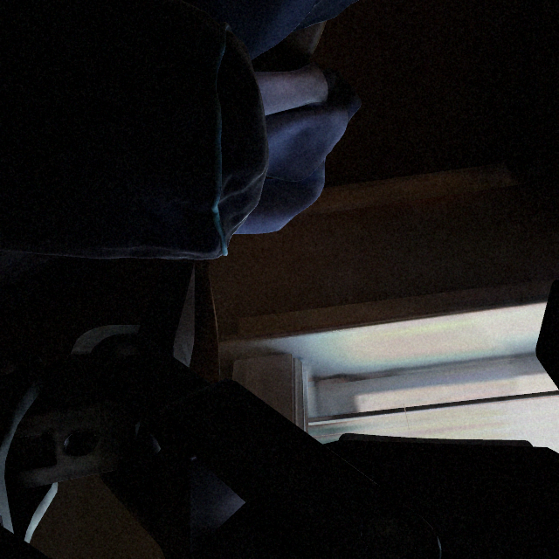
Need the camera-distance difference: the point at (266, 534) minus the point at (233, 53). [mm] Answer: -320 mm
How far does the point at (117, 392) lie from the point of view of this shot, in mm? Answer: 105 mm
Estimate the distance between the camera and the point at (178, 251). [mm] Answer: 427 mm
